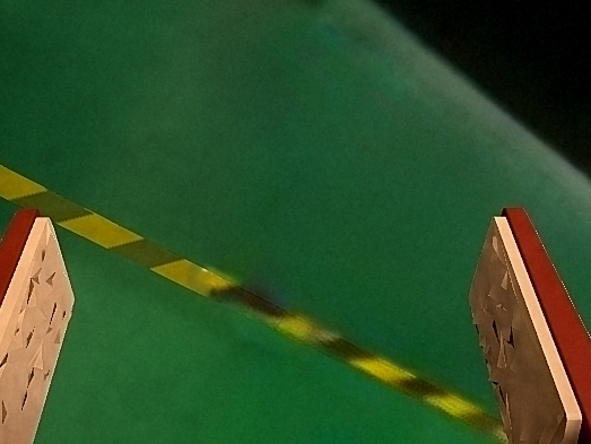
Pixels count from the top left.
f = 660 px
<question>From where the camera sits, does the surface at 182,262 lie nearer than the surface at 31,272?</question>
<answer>no</answer>
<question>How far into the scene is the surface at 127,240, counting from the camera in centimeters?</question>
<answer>approx. 108.7 centimeters</answer>
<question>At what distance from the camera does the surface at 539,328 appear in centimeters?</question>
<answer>approx. 9.7 centimeters</answer>
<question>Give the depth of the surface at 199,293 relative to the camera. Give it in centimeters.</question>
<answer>approx. 116.2 centimeters</answer>
